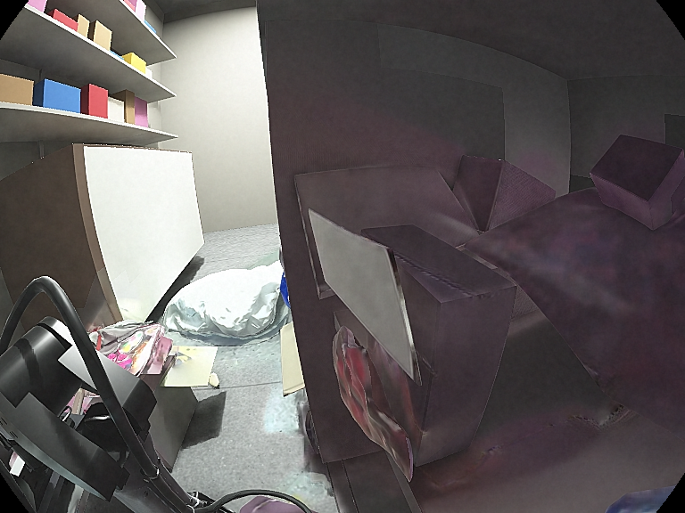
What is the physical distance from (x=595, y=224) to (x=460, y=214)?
136 mm

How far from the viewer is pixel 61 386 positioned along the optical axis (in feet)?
0.351

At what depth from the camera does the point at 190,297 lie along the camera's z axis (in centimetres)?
105.2

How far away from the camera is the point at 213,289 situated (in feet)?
3.410

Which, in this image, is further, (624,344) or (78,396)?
(78,396)

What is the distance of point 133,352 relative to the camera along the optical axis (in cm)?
54.0

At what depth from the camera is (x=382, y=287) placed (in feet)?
0.292

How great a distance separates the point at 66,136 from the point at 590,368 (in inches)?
75.46

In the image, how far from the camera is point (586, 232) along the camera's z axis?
0.543 feet

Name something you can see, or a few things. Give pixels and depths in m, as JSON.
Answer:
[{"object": "dark box", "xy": [617, 177], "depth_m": 0.148}, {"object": "white plastic bag", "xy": [245, 314], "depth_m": 1.006}]

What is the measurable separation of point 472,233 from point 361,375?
0.611ft

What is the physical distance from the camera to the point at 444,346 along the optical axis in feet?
0.333

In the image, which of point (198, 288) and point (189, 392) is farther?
point (198, 288)

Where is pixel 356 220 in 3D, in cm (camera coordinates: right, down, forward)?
(1.2, -3.0, 23.3)

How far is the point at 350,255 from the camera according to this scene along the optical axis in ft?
0.360

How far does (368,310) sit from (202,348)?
78.8cm

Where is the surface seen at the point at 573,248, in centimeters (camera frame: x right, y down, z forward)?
(16.7, -0.5, 15.4)

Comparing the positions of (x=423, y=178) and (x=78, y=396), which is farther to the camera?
(x=78, y=396)
